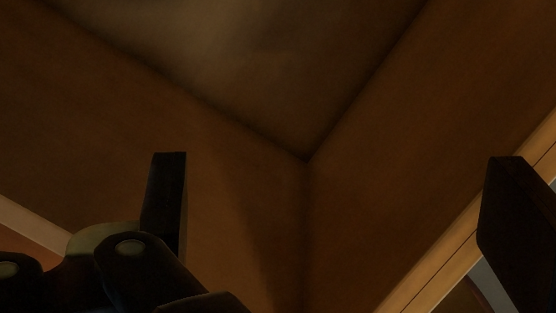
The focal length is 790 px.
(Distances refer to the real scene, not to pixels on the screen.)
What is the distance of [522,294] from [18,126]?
16.1cm

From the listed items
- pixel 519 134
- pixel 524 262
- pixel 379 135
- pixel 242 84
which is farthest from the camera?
pixel 242 84

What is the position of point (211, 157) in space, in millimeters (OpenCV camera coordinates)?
(-25, 0, 299)

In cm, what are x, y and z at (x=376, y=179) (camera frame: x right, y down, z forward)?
(3.2, 0.8, 26.0)

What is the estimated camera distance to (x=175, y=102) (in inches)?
12.47

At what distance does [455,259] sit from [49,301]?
117 millimetres

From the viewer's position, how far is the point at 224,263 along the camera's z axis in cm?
25.1

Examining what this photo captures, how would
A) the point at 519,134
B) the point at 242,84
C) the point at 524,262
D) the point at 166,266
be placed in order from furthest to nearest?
the point at 242,84 → the point at 519,134 → the point at 524,262 → the point at 166,266

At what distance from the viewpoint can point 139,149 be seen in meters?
0.274

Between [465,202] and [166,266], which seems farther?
[465,202]

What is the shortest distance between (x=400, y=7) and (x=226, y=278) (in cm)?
13.4

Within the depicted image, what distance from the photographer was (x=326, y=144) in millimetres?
333

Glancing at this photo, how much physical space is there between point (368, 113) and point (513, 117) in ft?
0.359

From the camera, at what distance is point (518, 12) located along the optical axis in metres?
0.228

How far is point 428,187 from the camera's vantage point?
0.725ft

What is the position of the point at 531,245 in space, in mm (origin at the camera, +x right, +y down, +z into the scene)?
(47, 16, 147)

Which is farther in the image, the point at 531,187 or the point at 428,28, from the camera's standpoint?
the point at 428,28

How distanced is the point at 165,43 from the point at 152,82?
1.7 cm

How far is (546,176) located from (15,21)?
0.200m

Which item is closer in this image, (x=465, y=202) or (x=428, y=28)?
(x=465, y=202)

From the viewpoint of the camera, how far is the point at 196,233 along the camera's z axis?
0.836 feet

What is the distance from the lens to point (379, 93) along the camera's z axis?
30.5 centimetres

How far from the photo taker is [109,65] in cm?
30.8
